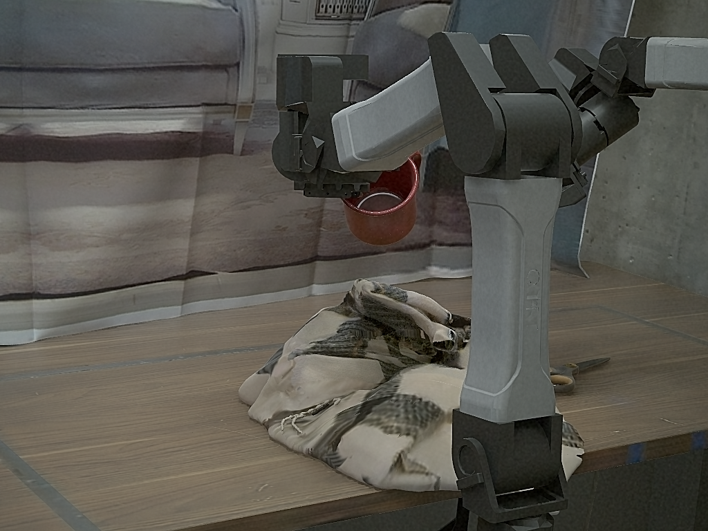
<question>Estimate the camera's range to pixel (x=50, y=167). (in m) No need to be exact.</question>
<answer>1.8</answer>
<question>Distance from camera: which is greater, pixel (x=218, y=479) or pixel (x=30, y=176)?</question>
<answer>pixel (x=30, y=176)</answer>
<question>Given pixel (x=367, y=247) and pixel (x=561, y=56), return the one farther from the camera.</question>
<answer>pixel (x=367, y=247)</answer>
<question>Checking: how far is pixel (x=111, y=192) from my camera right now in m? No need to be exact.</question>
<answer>1.8</answer>
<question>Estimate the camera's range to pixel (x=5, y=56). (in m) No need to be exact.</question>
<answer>1.8</answer>
